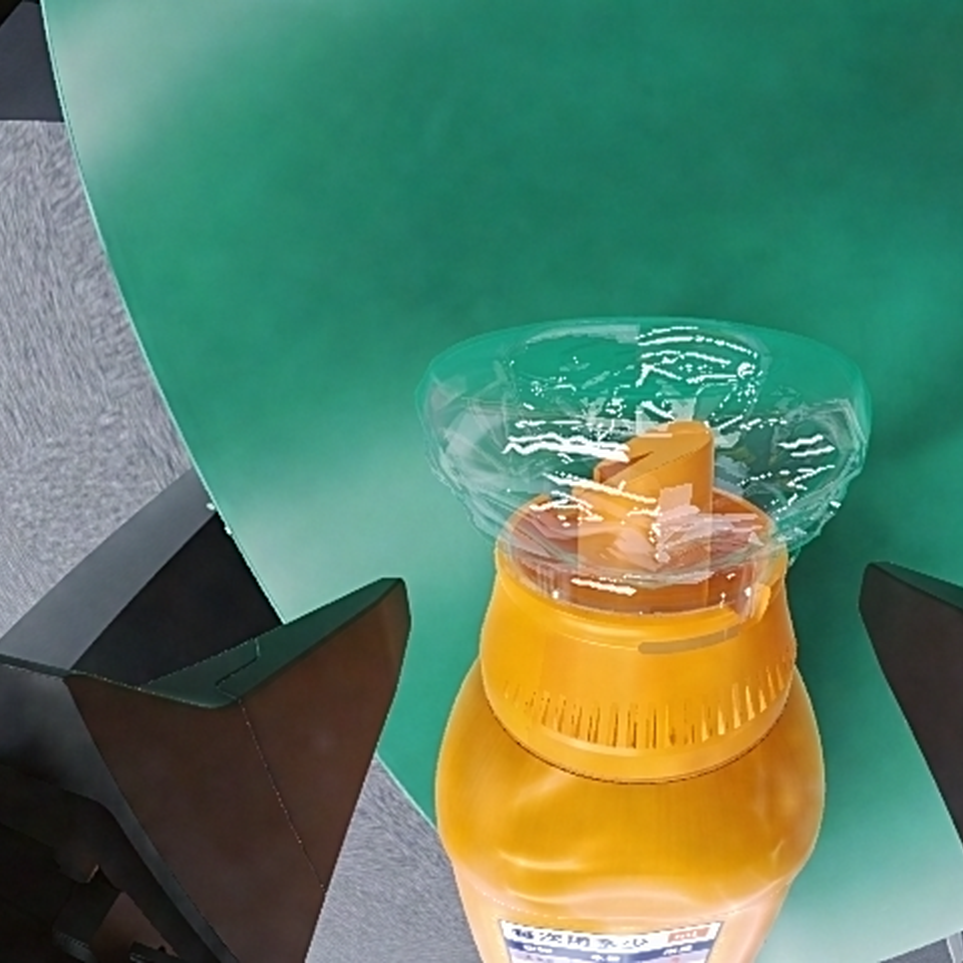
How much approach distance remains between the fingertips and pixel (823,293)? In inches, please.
Around 0.9 in forward.

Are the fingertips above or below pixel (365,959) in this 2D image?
The fingertips appear above pixel (365,959) in the 2D image.

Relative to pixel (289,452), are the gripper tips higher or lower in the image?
In the image, the gripper tips appear lower than pixel (289,452).

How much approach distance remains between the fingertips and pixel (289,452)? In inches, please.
Around 1.0 in forward.

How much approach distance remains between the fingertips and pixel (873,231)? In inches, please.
Around 0.8 in forward.

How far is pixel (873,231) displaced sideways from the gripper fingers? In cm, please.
Roughly 4.8 cm right for pixel (873,231).

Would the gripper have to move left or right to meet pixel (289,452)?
It's left for pixel (289,452).

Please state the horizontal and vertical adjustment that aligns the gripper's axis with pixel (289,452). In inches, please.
Go 3.0 in left and 0.8 in up.

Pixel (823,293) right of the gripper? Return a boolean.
True

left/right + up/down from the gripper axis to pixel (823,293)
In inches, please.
You'd move 1.5 in right and 2.2 in up.

